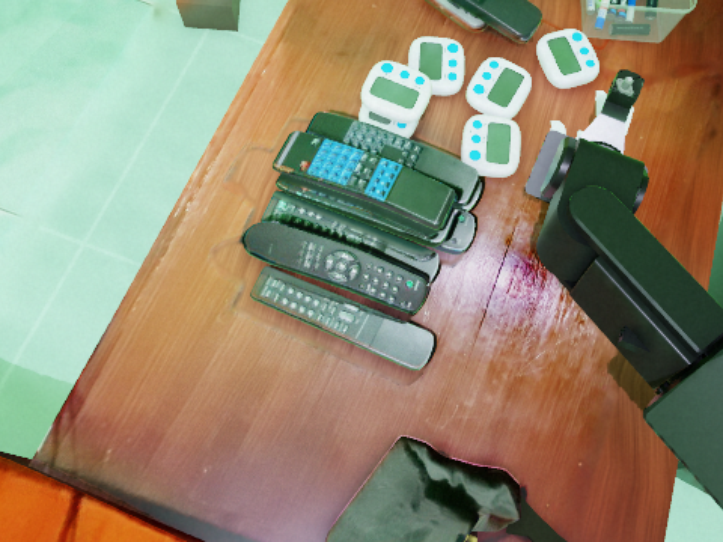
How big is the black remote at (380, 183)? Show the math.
Actual size ≈ 19.4 cm
Opposite edges: (281, 146), (450, 209)
Size in pixels = √((450 − 281)² + (209 − 146)²) = 180 px
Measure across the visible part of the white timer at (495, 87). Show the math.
Actual size ≈ 6.7 cm
Opposite edges: (473, 76), (524, 101)
Size in pixels = √((524 − 473)² + (101 − 76)²) = 57 px
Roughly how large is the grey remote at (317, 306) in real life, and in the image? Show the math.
Actual size ≈ 19.4 cm
Opposite edges: (256, 280), (430, 355)
Size in pixels = √((430 − 256)² + (355 − 280)²) = 189 px
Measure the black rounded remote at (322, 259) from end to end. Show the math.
Actual size ≈ 19.7 cm
Opposite edges: (245, 232), (425, 296)
Size in pixels = √((425 − 245)² + (296 − 232)²) = 191 px
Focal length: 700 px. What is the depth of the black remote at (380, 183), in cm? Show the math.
Depth = focal length × actual size ÷ size in pixels = 700 × 19.4 ÷ 180 = 75.4 cm
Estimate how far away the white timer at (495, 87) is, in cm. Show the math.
Depth = focal length × actual size ÷ size in pixels = 700 × 6.7 ÷ 57 = 82.3 cm
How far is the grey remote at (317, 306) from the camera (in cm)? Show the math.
Depth = focal length × actual size ÷ size in pixels = 700 × 19.4 ÷ 189 = 71.9 cm
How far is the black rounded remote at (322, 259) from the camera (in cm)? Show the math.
Depth = focal length × actual size ÷ size in pixels = 700 × 19.7 ÷ 191 = 72.2 cm
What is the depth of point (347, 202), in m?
0.737
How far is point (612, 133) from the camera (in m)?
0.663
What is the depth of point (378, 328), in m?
0.717
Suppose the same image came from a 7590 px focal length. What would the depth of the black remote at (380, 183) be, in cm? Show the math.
Depth = focal length × actual size ÷ size in pixels = 7590 × 19.4 ÷ 180 = 818.0 cm
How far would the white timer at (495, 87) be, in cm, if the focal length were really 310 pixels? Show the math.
Depth = focal length × actual size ÷ size in pixels = 310 × 6.7 ÷ 57 = 36.4 cm
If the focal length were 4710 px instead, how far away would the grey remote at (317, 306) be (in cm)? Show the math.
Depth = focal length × actual size ÷ size in pixels = 4710 × 19.4 ÷ 189 = 483.5 cm
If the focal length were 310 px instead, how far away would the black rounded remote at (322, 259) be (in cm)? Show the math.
Depth = focal length × actual size ÷ size in pixels = 310 × 19.7 ÷ 191 = 32.0 cm
